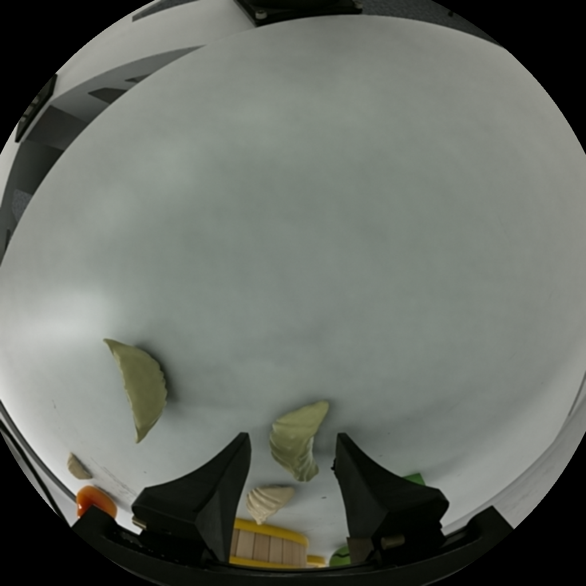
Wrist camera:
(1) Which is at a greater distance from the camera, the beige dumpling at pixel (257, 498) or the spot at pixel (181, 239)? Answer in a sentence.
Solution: Measured from the camera, the farther of the beige dumpling at pixel (257, 498) and the spot at pixel (181, 239) is the beige dumpling at pixel (257, 498).
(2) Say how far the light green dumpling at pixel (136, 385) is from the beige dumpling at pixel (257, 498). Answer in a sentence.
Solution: The estimated distance from the beige dumpling at pixel (257, 498) to the light green dumpling at pixel (136, 385) is 5.0 inches.
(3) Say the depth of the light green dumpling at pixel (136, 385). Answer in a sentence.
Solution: The camera sees the light green dumpling at pixel (136, 385) at a depth of 3.4 inches.
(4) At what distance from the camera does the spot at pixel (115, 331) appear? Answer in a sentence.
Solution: In camera coordinates, the spot at pixel (115, 331) has a depth of 4.0 inches.
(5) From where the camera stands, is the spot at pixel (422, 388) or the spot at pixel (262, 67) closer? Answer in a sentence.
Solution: Measured from the camera, the closer of the spot at pixel (422, 388) and the spot at pixel (262, 67) is the spot at pixel (262, 67).
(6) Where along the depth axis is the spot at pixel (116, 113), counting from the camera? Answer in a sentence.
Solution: The depth of the spot at pixel (116, 113) is 2.9 inches.
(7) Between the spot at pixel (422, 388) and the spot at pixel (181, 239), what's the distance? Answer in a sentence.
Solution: Going straight from the spot at pixel (422, 388) to the spot at pixel (181, 239) covers 6.1 inches.
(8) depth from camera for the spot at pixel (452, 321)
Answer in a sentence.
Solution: Looking through the camera, the spot at pixel (452, 321) is about 4.0 inches away.
